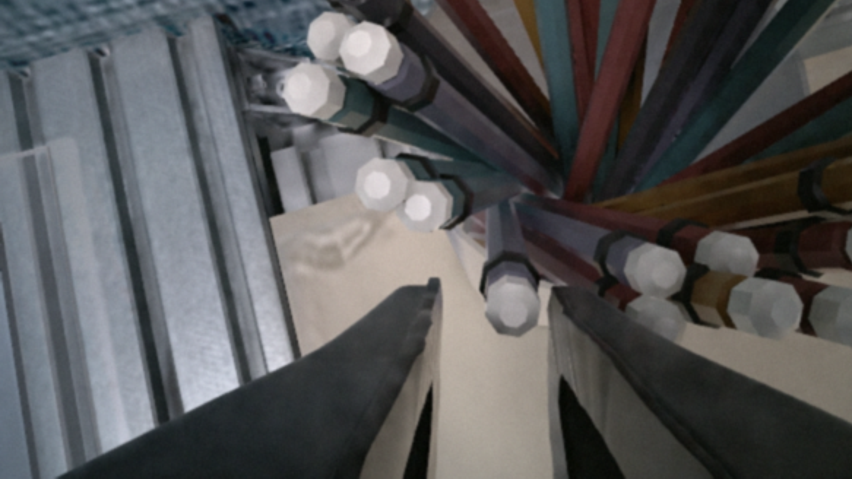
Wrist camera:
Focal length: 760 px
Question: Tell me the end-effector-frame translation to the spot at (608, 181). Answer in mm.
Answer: 33 to the right, then 18 down, then 96 forward

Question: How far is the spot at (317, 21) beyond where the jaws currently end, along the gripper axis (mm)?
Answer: 16

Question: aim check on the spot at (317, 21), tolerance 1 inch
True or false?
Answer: False.

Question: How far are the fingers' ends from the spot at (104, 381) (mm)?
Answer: 201

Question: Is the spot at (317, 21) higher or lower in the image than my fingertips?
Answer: Higher.

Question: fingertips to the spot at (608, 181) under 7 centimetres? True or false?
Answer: False.

